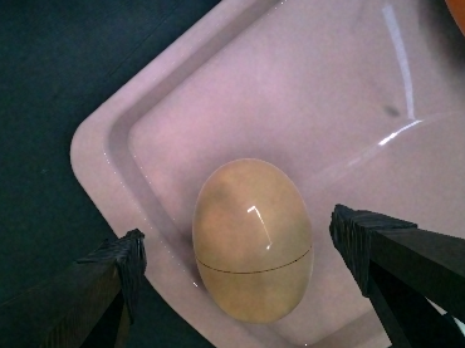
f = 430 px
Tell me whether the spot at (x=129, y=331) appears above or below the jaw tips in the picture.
below
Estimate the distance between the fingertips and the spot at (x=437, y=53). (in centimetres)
9.7
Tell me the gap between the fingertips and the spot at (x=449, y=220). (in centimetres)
9.3
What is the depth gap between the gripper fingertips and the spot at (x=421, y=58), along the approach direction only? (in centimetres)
3.7
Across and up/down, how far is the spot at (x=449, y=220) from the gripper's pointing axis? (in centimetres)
8.9 right and 1.4 down
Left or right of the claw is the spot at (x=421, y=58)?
right
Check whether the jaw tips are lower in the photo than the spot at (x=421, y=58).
yes
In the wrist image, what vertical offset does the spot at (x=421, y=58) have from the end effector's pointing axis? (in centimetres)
4.8 up
